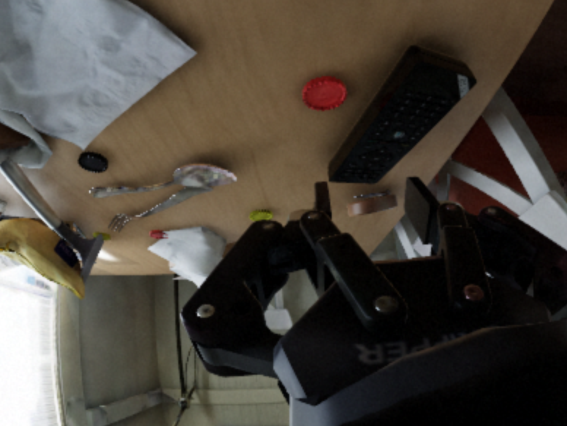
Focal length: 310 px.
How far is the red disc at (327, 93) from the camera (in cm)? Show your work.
Real size ≈ 3.2 cm
Edges: (302, 93), (346, 93)
Size in the image = 346 - 302 = 44 px
Distance from the camera = focal length * real size / size in the image = 310 * 3.2 / 44 = 22.5 cm
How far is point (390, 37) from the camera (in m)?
0.178
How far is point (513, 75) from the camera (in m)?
1.239
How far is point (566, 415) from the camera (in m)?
0.024
